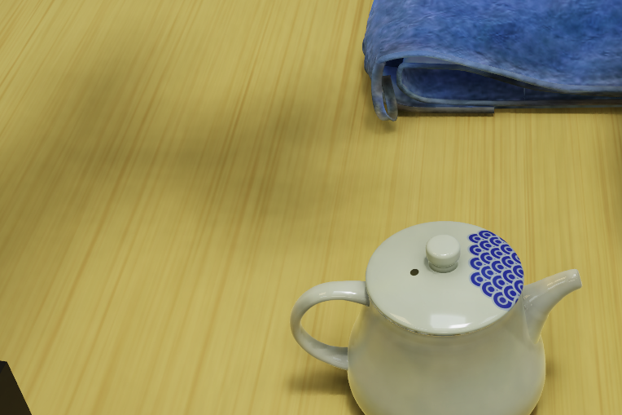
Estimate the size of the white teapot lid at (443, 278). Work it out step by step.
Actual size ≈ 6.3 cm
Edge pixels: (364, 278), (524, 278)
Size in pixels = 524 - 364 = 160 px
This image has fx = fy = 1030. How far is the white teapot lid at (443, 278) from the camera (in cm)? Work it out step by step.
Distance = focal length · actual size / size in pixels = 1030 · 6.3 / 160 = 40.6 cm
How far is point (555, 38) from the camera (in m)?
0.614
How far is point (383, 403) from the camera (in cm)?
42.3
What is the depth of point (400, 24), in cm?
61.7
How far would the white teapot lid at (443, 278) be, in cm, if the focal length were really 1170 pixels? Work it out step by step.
Distance = focal length · actual size / size in pixels = 1170 · 6.3 / 160 = 46.1 cm
